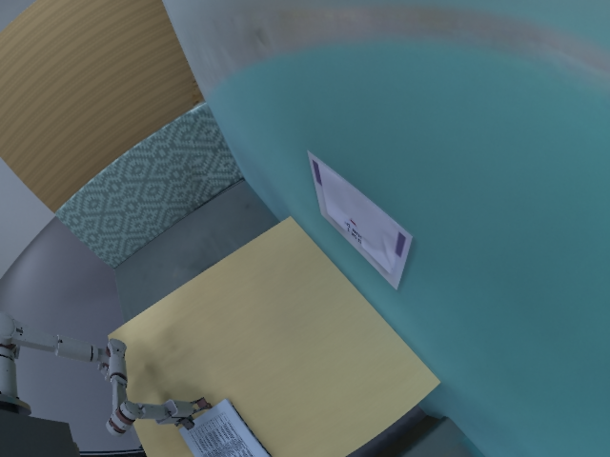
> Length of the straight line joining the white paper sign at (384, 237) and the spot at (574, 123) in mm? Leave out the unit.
365
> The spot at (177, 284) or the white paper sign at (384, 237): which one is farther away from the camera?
spot at (177, 284)
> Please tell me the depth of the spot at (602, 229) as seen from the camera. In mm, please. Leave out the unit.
105
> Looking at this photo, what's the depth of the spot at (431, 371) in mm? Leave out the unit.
621
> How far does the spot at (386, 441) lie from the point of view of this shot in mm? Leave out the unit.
1028
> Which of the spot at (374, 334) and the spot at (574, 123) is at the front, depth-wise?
spot at (574, 123)
